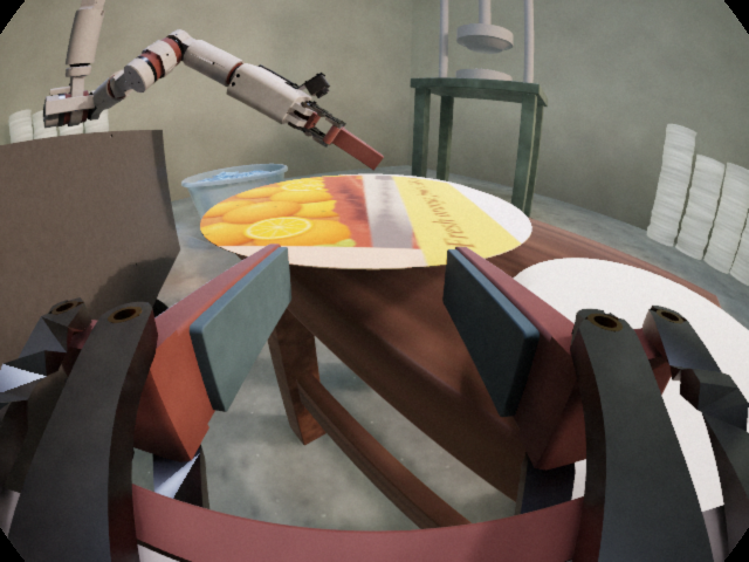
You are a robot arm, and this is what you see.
> Looking at this frame, how far are the fingertips from point 94,241? Tell me briefly.
Point 94,241 is located 225 millimetres from the end effector's fingertips.
> lateral offset of point 262,95 from the gripper fingers? Use a full sentence.
For the fingers to line up with point 262,95, the hand should shift 120 millimetres left.
> What lateral correction lines the TCP up with point 155,138? Use a full sentence.
Measured sideways from the fingers, the position of point 155,138 is 288 millimetres left.
> Tool tip moves 400 millimetres along its heading. Still short of point 155,138 afterwards? Answer yes or no.
no
> After going 400 millimetres forward, am I still short of point 262,95? Answer yes or no.
no
> Should the gripper go up or down in the onboard camera view so it's aimed squarely at point 155,138? Use a full sentence.
As shown by the wrist cam, the gripper reaches point 155,138 in aim by moving up.
